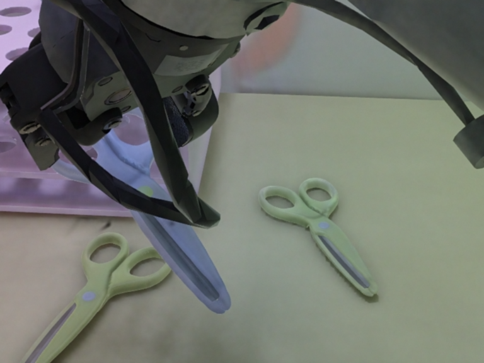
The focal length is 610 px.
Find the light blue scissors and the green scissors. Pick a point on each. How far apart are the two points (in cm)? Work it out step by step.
Light blue scissors: at (202, 272), depth ≈ 27.7 cm
Green scissors: at (338, 244), depth ≈ 42.4 cm
Offset across the image ≈ 8.5 cm
Depth offset = 42.4 - 27.7 = 14.7 cm
Total distance = √(offset across the image² + depth offset²) = √(8.5² + 14.7²) = 17.0 cm
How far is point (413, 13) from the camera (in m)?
0.079
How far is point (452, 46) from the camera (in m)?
0.075
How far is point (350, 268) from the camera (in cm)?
40.8
